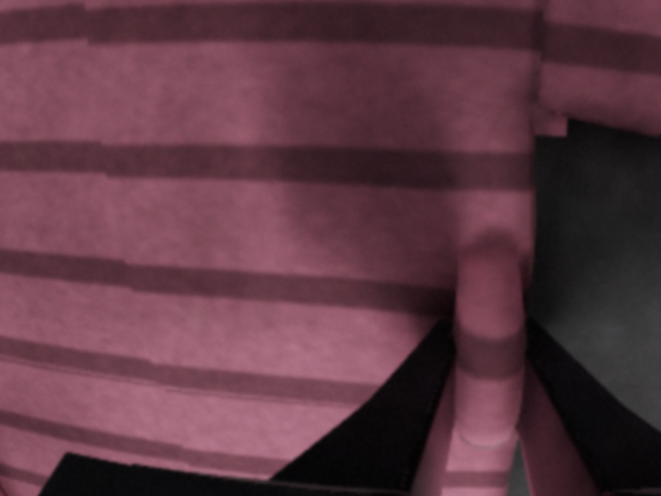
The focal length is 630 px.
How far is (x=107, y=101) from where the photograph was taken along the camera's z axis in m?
0.11

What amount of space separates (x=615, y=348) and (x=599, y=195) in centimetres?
3.7

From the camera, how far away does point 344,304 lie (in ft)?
0.41

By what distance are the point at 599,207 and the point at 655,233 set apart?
0.01m

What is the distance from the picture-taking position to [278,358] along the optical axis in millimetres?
134

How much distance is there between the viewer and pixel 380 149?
107mm

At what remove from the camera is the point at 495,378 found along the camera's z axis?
0.334 ft

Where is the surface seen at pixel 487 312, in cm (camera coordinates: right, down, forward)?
(2.6, 1.1, 10.3)

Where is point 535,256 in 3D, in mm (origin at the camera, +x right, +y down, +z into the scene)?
(39, 2, 117)

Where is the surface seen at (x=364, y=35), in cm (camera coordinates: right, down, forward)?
(0.5, -3.5, 9.9)

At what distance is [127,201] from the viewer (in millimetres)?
123

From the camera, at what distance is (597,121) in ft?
0.32

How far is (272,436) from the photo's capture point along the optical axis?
0.479 ft

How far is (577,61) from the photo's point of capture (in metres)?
0.09

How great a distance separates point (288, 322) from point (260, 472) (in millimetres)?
50

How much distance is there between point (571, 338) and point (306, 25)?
8.2 cm
